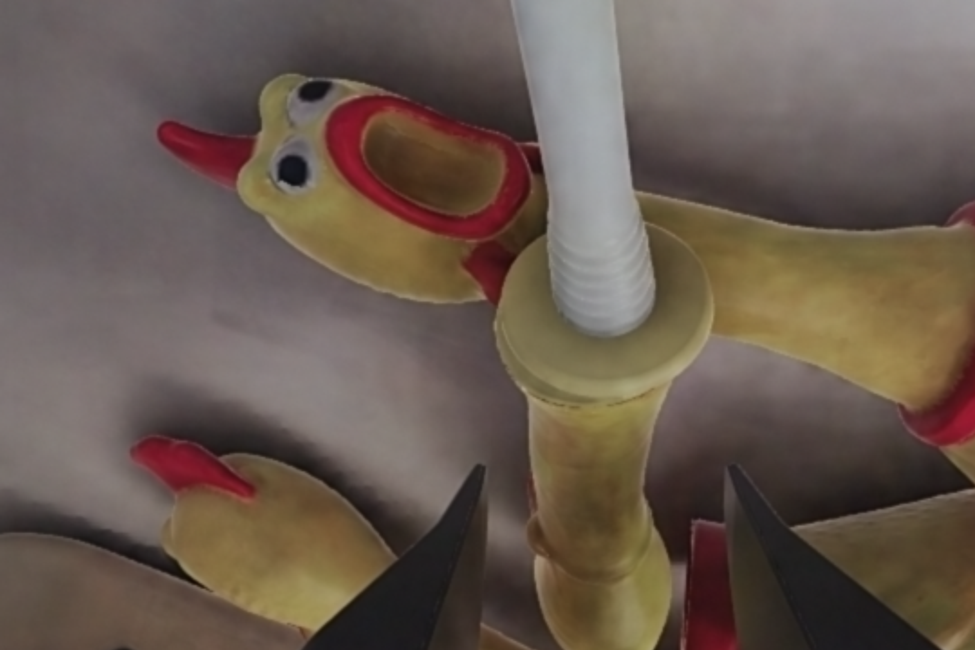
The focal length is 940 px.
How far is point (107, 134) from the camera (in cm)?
20.2
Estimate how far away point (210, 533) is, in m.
0.233
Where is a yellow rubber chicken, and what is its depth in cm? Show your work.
Position in the image: (233, 529)
Endpoints: (211, 590), (286, 464)
Span in pixels = √((286 − 211)² + (590 − 464)²) = 147 px
Physical span ≈ 3.6 cm
Distance = focal length × physical span / span in pixels = 940 × 3.6 / 147 = 23.0 cm
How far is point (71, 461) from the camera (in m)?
0.261
